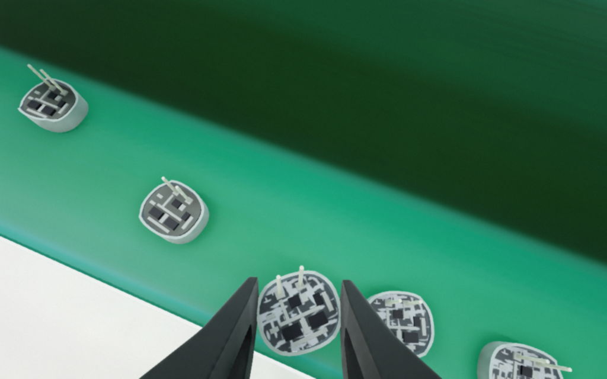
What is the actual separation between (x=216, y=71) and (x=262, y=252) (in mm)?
114

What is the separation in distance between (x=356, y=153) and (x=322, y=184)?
26 millimetres

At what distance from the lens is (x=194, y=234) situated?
0.480 feet

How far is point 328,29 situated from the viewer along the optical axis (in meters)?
0.205

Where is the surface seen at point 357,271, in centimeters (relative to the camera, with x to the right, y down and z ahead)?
(2.5, 3.8, 14.7)

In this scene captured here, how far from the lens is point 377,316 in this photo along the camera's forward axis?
3.17 inches

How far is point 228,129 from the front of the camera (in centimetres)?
17.5

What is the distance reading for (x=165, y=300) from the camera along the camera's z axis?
140 millimetres

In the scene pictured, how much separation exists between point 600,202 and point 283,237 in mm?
165

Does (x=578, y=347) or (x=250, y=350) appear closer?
(x=250, y=350)

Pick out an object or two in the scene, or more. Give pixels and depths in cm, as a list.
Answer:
- grey housing (422, 350): 12.5 cm

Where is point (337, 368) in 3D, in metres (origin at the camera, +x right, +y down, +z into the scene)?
(0.014, 0.075, 0.132)

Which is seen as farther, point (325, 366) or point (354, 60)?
point (354, 60)

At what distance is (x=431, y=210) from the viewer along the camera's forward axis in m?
0.159

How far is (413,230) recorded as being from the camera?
0.508ft

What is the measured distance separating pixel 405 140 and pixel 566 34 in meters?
0.144

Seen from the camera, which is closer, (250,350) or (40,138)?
(250,350)

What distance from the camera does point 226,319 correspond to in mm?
77
